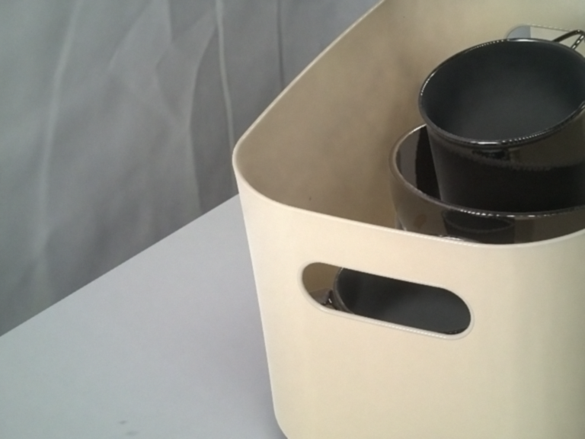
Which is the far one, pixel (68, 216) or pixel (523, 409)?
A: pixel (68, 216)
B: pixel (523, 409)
A
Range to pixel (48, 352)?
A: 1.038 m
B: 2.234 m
A
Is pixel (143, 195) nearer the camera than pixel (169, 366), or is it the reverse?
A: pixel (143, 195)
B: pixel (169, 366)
B
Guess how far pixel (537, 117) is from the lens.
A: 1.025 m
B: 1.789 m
A
